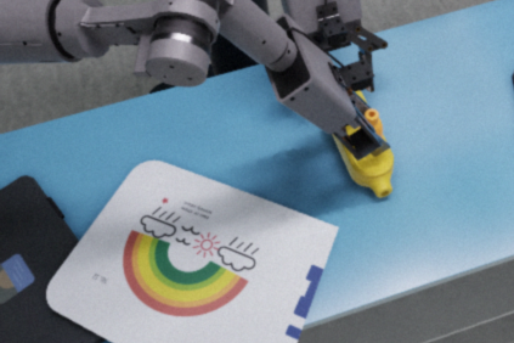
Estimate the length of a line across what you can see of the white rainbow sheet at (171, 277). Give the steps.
Real span ≈ 29.3 cm
Endpoints: (79, 243), (302, 327)
Span in pixels = √((302 - 79)² + (327 - 243)²) = 238 px
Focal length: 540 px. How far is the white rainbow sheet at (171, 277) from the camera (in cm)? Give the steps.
Distance from the camera = focal length × real span / span in pixels = 540 × 29.3 / 238 = 66.5 cm
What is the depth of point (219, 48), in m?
1.179
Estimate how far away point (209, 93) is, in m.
0.809
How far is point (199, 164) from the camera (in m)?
0.743
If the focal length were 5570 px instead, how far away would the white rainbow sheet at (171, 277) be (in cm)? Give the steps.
Distance from the camera = focal length × real span / span in pixels = 5570 × 29.3 / 238 = 685.7 cm
